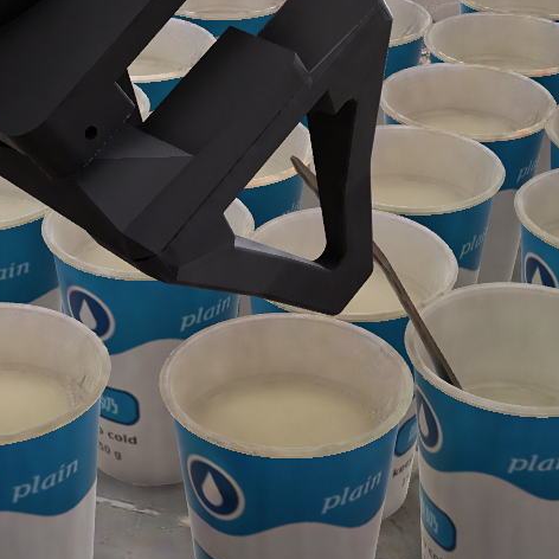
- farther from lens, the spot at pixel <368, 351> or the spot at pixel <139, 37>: the spot at pixel <368, 351>
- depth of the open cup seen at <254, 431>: 0.420 meters
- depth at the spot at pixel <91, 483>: 0.420 meters
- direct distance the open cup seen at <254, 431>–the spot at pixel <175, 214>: 0.179 meters
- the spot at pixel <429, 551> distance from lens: 0.453 meters
